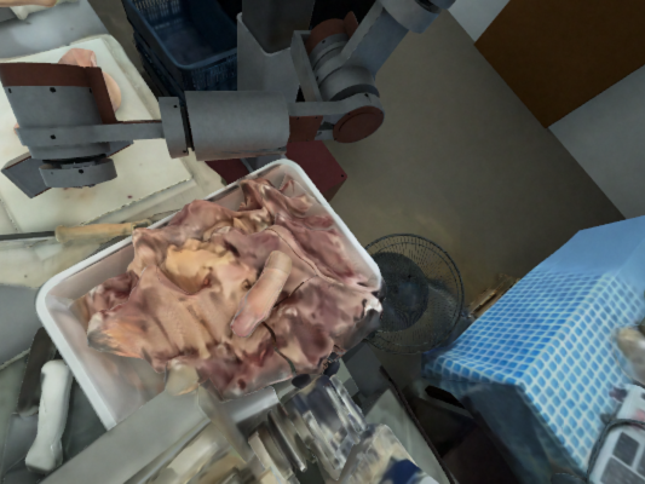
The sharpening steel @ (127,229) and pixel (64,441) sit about 0.303 metres from each other.
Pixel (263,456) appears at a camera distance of 0.312 metres.
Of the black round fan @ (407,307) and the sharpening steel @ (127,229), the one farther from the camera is the black round fan.
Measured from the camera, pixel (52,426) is 0.342 metres away.
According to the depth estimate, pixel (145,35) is 1.232 metres from the camera.
